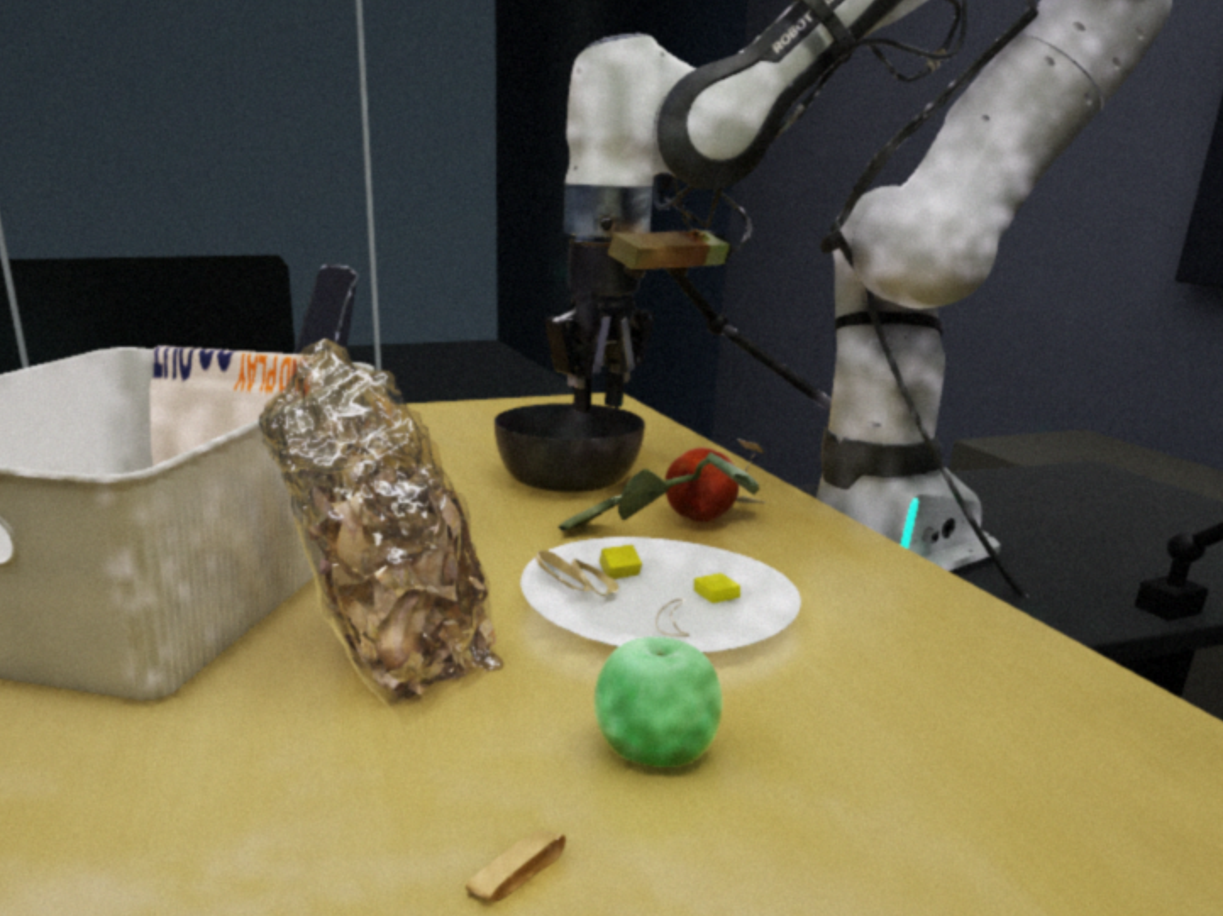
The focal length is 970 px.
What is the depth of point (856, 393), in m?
1.016
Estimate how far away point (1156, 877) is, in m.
0.499
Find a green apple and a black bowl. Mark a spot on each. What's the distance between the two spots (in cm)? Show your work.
Green apple: at (676, 722), depth: about 55.9 cm
Black bowl: at (612, 447), depth: about 103.9 cm
Offset across the image: about 22.3 cm
Depth offset = 103.9 - 55.9 = 48.0 cm
Total distance = sqrt(offset across the image^2 + depth offset^2) = sqrt(22.3^2 + 48.0^2) = 52.9 cm
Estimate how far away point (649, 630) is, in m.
0.752
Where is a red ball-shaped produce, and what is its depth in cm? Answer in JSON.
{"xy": [697, 481], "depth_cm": 94.5}
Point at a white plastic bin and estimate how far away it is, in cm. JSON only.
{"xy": [11, 488], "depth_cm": 59.1}
